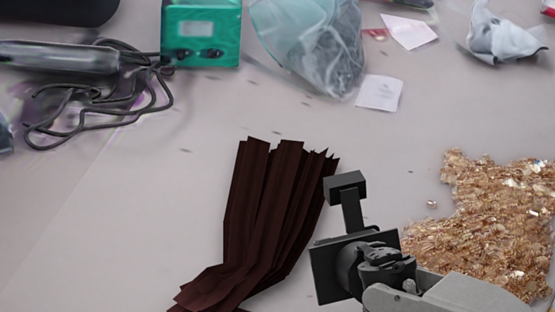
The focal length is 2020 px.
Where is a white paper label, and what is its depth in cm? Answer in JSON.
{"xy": [375, 98], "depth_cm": 260.5}
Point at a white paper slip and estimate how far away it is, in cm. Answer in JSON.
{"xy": [414, 33], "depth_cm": 270.7}
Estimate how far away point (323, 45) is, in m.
2.610
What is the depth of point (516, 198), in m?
2.455
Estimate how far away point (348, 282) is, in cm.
213.9
